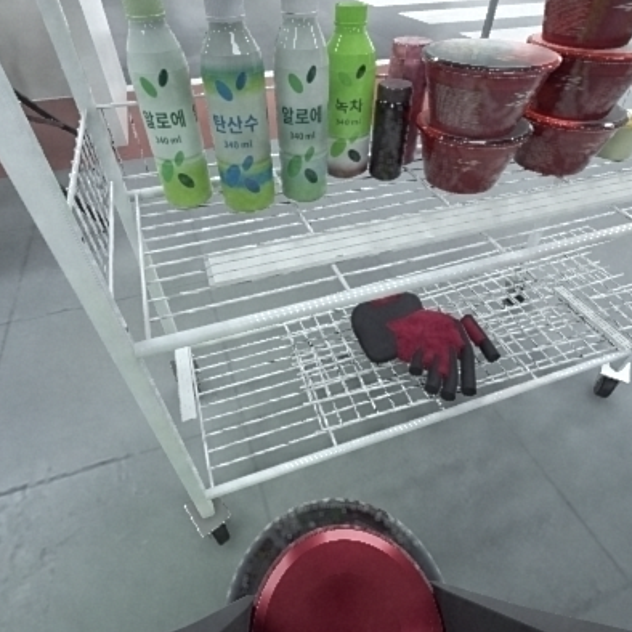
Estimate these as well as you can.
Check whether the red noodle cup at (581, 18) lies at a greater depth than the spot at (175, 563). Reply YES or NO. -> NO
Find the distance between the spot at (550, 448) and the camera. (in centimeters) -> About 63.4 cm.
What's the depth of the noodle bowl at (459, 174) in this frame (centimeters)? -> About 43.1 cm.
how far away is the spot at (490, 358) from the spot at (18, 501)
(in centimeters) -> Approximately 72.1 cm.
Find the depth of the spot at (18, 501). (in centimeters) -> I'd say 57.8 cm.
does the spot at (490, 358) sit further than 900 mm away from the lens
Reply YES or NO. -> NO
